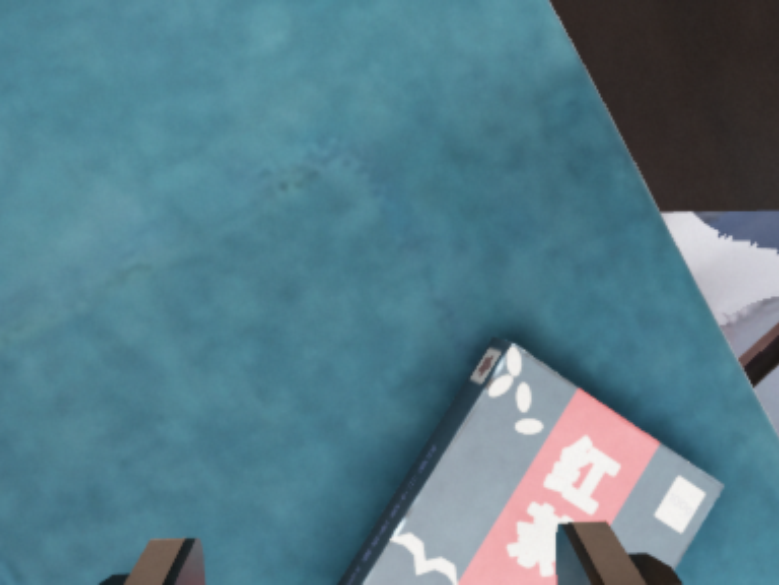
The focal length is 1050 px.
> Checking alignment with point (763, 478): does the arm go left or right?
Right.
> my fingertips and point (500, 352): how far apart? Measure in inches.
7.9in.
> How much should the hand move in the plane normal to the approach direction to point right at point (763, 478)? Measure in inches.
Right: 5.7in, then down: 2.4in.
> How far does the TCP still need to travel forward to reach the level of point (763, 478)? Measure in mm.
233mm.
